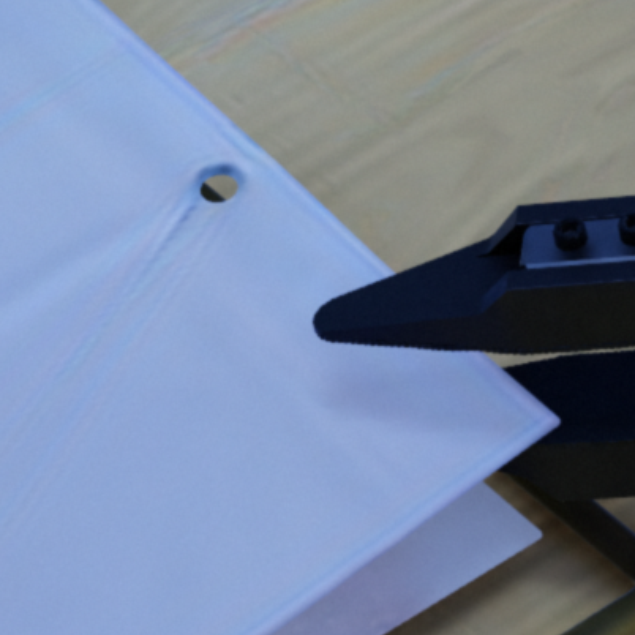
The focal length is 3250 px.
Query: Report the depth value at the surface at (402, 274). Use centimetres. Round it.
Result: 51 cm.
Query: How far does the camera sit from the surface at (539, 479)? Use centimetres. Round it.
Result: 52 cm.
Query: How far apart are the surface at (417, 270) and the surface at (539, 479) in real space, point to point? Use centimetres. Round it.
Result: 4 cm.
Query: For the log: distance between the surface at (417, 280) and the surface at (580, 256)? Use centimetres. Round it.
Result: 3 cm.
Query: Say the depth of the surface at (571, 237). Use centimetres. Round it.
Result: 49 cm.
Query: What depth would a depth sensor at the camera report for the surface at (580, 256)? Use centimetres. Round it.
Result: 49 cm.
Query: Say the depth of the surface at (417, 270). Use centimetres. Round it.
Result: 51 cm.
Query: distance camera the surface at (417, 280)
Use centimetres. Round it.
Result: 51 cm.
